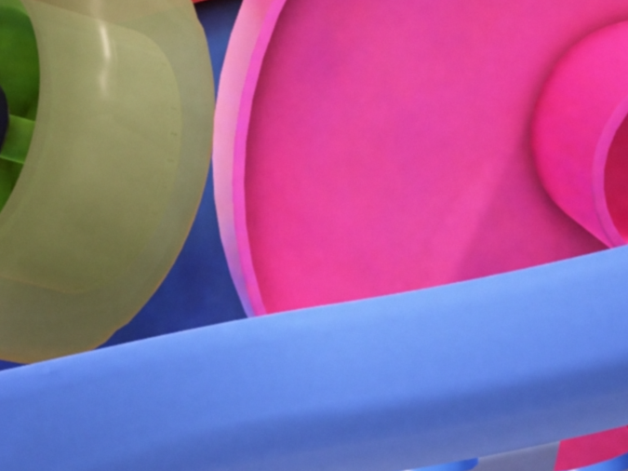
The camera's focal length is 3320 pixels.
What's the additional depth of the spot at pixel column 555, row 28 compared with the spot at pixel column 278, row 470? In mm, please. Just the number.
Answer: 262
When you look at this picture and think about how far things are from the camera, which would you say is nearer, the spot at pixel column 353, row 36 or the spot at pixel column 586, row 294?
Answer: spot at pixel column 586, row 294
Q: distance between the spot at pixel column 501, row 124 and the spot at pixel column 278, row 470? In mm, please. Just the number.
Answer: 268
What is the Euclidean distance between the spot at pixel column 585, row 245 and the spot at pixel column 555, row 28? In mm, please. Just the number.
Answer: 37
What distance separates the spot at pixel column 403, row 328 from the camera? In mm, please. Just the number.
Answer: 259
